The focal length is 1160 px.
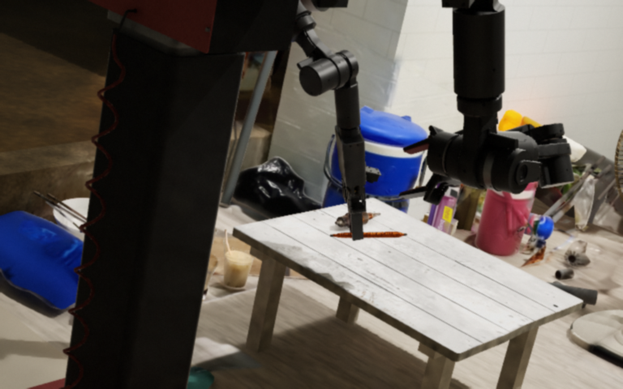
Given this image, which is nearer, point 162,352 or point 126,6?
point 126,6

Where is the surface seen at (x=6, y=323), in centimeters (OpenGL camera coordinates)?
(-64.6, -27.5, -245.9)

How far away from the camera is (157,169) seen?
5.769 ft

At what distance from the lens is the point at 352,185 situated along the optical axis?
2253 millimetres

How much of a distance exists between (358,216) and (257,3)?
0.748 meters

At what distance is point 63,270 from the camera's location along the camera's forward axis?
101.87 inches

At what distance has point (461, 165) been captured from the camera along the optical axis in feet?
5.549

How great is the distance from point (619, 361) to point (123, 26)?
1619 millimetres

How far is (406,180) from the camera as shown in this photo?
119.89 inches

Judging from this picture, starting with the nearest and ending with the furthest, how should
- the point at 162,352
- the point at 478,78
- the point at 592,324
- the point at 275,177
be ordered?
1. the point at 478,78
2. the point at 162,352
3. the point at 592,324
4. the point at 275,177

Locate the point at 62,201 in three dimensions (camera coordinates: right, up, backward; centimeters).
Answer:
(-62.1, -1.7, -288.4)

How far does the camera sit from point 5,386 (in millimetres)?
2228

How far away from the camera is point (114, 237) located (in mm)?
1840

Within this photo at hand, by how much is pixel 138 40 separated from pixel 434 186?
2.223 ft

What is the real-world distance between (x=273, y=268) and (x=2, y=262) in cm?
63.6

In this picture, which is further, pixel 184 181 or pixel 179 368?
pixel 179 368

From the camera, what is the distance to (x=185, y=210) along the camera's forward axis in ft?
6.004

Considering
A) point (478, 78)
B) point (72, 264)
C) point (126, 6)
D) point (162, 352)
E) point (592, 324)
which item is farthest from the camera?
point (592, 324)

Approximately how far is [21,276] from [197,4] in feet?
3.779

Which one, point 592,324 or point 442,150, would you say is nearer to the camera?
point 442,150

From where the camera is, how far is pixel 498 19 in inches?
63.02

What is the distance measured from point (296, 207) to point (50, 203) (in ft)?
2.344

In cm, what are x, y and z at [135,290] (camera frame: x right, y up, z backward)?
(-27.8, -15.2, -182.7)
